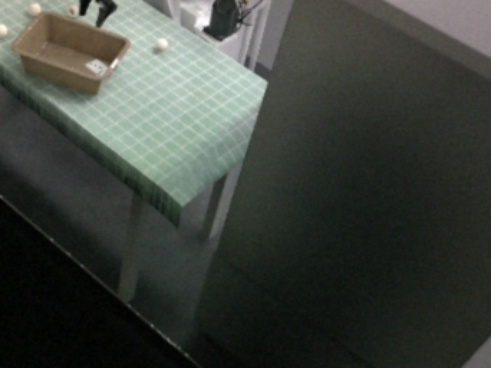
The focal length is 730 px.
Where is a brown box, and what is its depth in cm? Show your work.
Position in the image: (96, 55)
Opposite edges: (18, 34), (116, 68)
Apparent size = sqrt((116 - 18)**2 + (68 - 34)**2) = 104 px
Real size ~ 31.4 cm
Distance = focal length * real size / apparent size = 730 * 31.4 / 104 = 220.4 cm
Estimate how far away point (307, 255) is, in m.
1.909
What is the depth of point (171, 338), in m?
2.542
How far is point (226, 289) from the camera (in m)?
2.238
